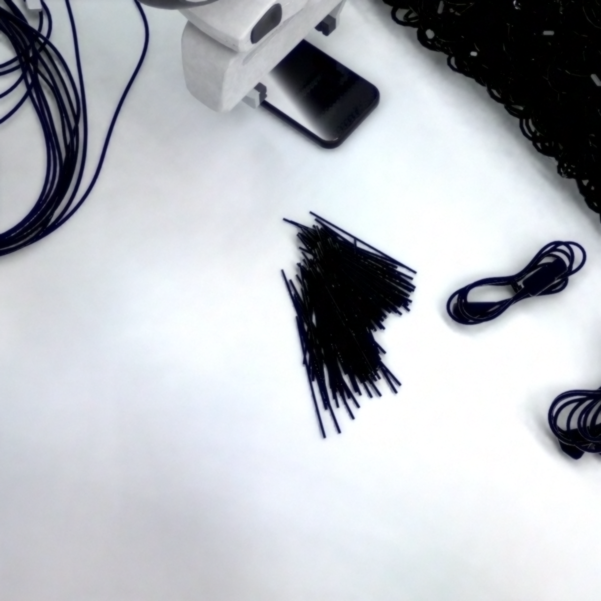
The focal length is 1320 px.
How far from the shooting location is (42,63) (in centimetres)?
111.8

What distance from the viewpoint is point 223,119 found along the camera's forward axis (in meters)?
1.098

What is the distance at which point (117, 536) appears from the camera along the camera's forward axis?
944mm

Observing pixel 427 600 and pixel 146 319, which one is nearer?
pixel 427 600

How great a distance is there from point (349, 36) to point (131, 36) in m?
0.188

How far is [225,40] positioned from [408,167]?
213mm

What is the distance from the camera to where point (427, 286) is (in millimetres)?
1024

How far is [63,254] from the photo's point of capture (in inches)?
41.18

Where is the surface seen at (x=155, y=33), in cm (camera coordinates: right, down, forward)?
(-12.5, -23.1, 113.9)

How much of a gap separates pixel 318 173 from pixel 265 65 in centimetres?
10.8

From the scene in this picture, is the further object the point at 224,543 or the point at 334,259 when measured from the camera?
the point at 334,259

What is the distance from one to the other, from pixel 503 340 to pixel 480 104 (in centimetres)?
21.5

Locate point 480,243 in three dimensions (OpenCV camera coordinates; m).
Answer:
(0.142, -0.045, 1.040)

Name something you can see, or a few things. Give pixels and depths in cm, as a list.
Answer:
- black cable [1, 247]: 104.1 cm

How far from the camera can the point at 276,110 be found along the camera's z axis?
3.570 ft

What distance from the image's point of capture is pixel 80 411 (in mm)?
987

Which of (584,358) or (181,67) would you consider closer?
(584,358)

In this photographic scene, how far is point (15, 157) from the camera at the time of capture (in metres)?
1.087
